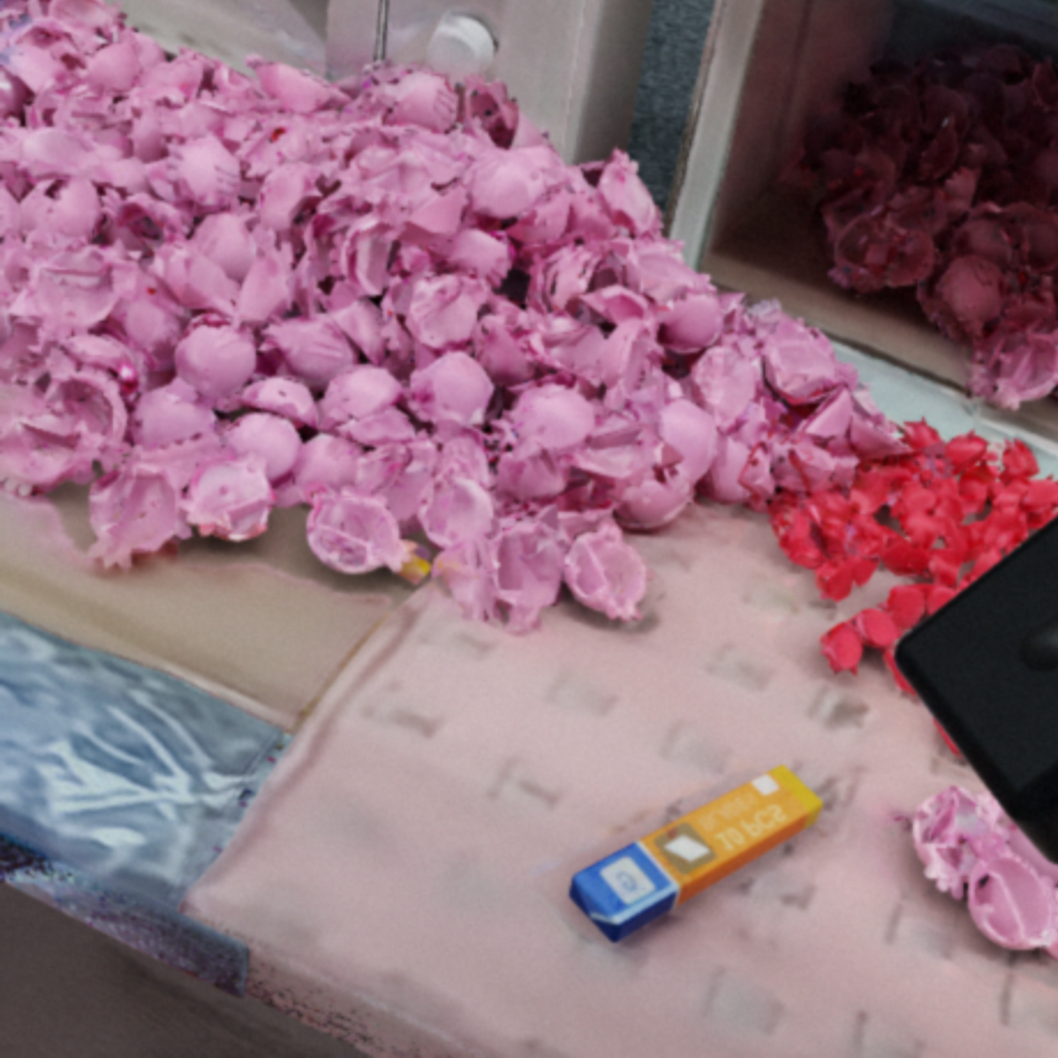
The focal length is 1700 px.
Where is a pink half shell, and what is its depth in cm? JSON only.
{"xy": [231, 510], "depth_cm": 53.4}
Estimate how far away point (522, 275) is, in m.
0.633
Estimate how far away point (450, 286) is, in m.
0.583
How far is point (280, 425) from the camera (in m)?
0.562
